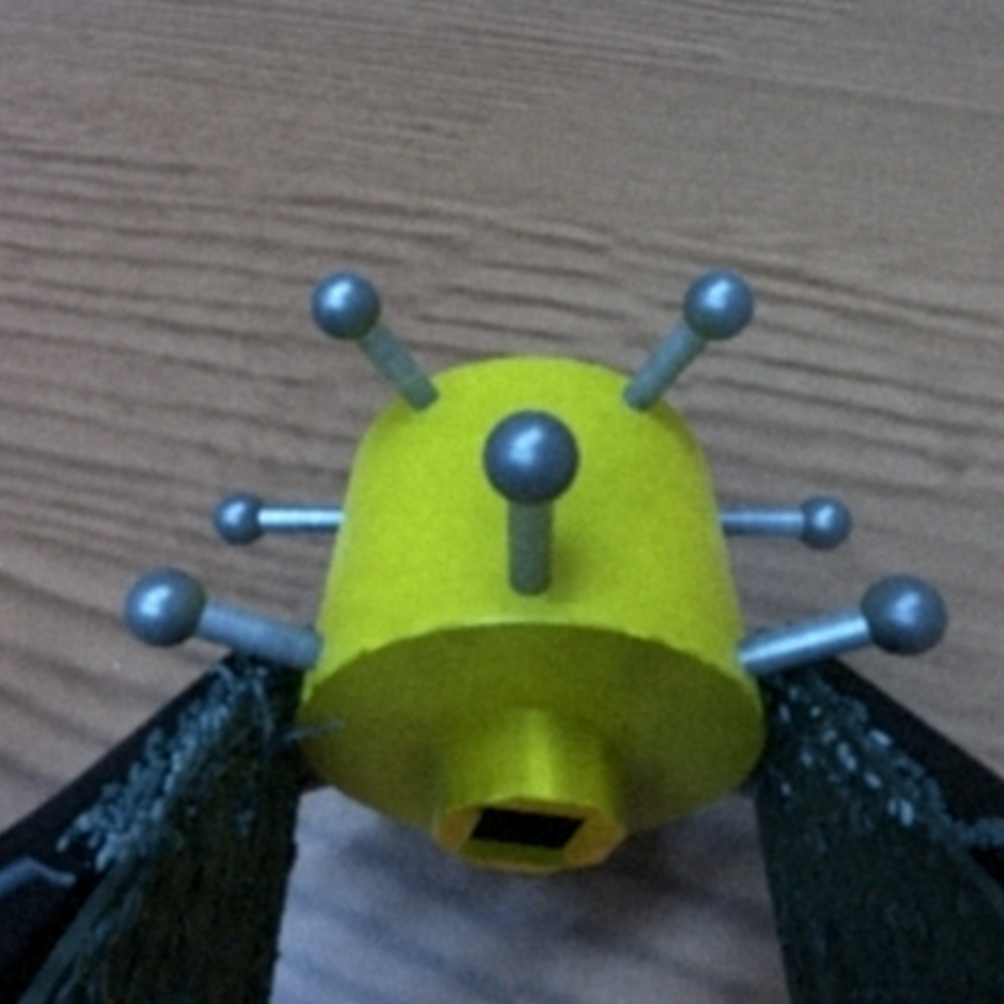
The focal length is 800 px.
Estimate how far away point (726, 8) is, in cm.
26.9
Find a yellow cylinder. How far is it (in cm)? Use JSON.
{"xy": [492, 633], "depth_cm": 6.5}
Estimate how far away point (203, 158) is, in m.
0.223
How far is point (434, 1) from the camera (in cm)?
27.5
